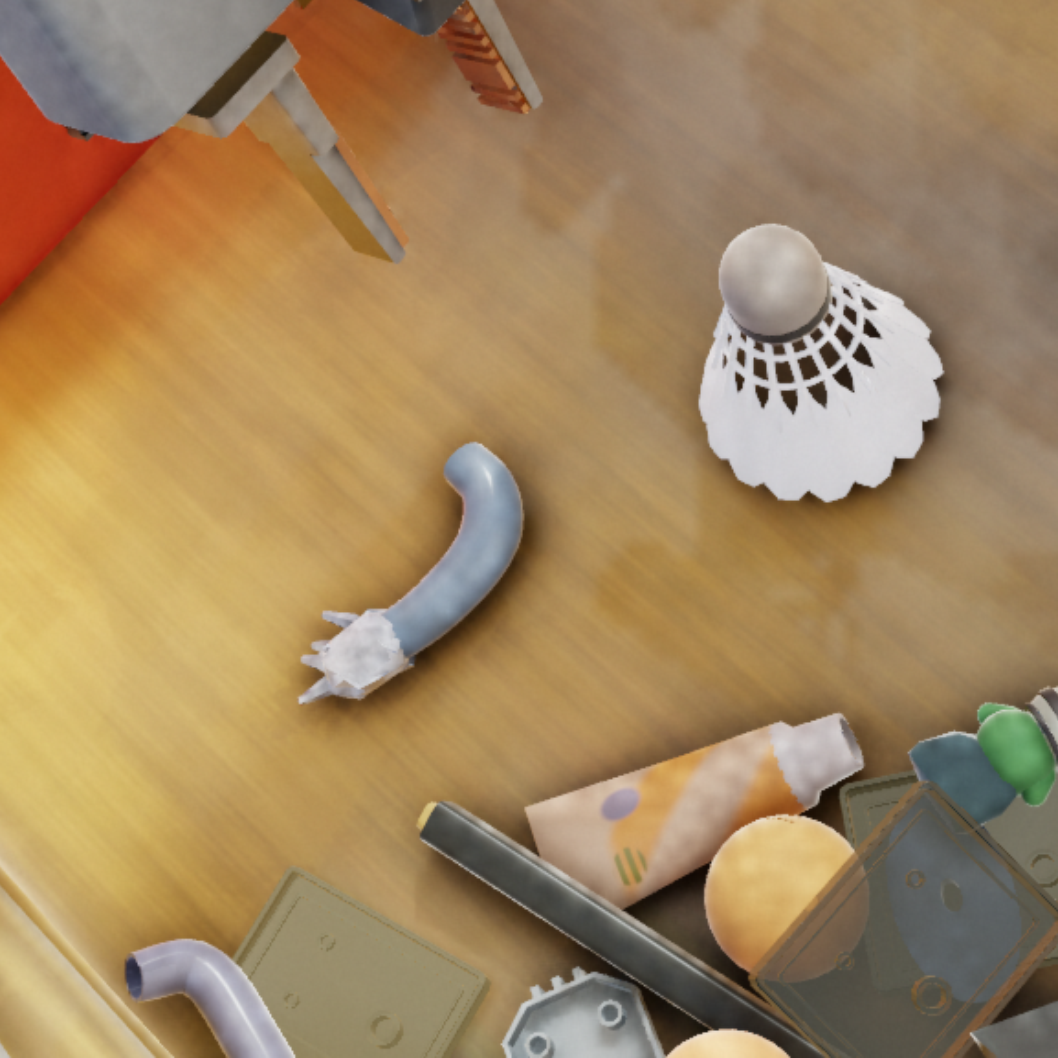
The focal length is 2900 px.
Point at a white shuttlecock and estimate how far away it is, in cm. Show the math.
Location: (827, 451)
Edge pixels: (710, 351), (935, 386)
Size in the image = √((935 − 710)² + (386 − 351)²) = 228 px
Real size ≈ 5.9 cm
Depth = focal length × real size / size in the image = 2900 × 5.9 / 228 = 75.0 cm
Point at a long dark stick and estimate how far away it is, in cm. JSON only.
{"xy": [563, 910], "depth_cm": 69.5}
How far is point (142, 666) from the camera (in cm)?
77.1
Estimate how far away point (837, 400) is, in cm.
71.7
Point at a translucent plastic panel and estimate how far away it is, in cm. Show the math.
Location: (923, 879)
Edge pixels: (821, 1053), (1001, 847)
Size in the image = √((1001 − 821)² + (1053 − 847)²) = 274 px
Real size ≈ 6.3 cm
Depth = focal length × real size / size in the image = 2900 × 6.3 / 274 = 66.7 cm
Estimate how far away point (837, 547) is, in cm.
73.4
